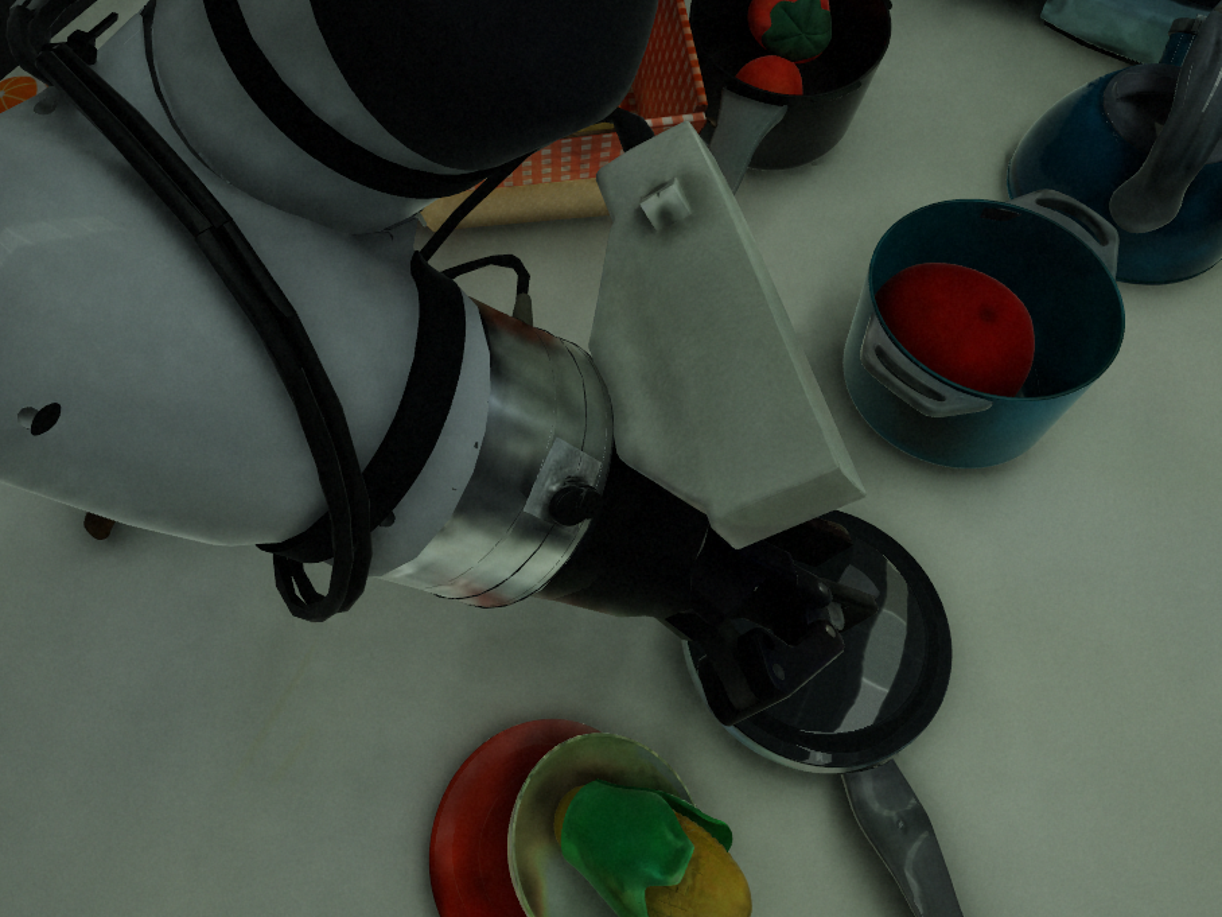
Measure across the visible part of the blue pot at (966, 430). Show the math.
True span: about 13.1 cm
Edge pixels: (973, 199), (993, 465)
Span in the image = sqrt((993 - 973)^2 + (465 - 199)^2) = 267 px
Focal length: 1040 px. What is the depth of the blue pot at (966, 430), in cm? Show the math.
Depth = focal length * true span / span in the image = 1040 * 13.1 / 267 = 51.0 cm
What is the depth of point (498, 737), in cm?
45.1
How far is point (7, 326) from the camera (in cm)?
20.8
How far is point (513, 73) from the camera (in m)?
0.223
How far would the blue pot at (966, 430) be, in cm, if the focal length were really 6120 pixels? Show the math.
Depth = focal length * true span / span in the image = 6120 * 13.1 / 267 = 300.3 cm
